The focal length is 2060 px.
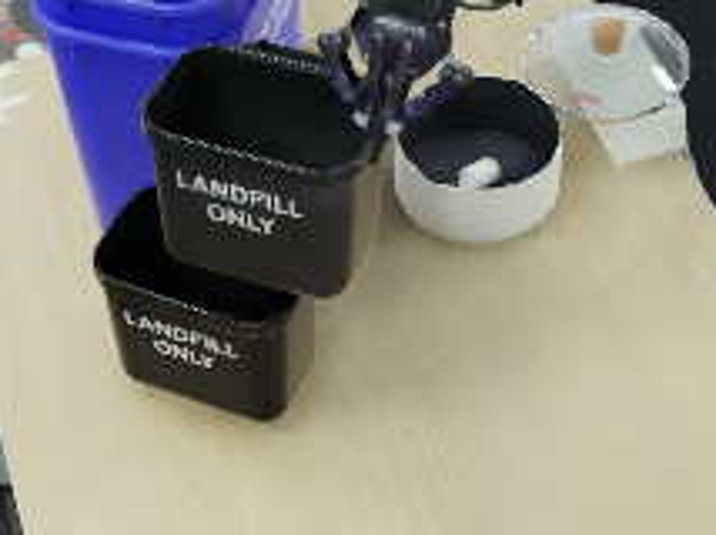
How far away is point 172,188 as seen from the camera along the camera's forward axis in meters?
1.679

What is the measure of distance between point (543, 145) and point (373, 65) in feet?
1.653

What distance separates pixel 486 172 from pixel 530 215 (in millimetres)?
72

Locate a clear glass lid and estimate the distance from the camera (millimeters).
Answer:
[600, 75], 2061 millimeters

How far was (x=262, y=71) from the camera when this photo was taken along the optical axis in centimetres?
171.5

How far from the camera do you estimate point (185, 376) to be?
185.0 cm

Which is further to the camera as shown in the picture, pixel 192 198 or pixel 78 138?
pixel 78 138

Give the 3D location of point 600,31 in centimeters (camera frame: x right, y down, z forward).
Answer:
(24.2, -23.6, 205.4)

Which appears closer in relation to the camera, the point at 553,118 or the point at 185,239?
the point at 185,239

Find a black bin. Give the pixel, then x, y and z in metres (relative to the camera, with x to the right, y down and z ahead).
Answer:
(232, 118), at (-0.108, -0.128, 1.762)

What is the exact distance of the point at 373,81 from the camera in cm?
161.5

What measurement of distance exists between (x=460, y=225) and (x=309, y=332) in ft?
0.754

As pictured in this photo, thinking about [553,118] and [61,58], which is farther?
[553,118]

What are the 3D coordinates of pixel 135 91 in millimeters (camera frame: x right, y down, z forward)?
(-198, -156, 1824)

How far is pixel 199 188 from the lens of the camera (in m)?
1.666

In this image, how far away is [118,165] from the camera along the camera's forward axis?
1.916m

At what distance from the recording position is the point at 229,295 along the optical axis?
1.928 m

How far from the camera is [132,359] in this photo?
186.7 cm

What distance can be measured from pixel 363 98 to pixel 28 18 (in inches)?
37.13
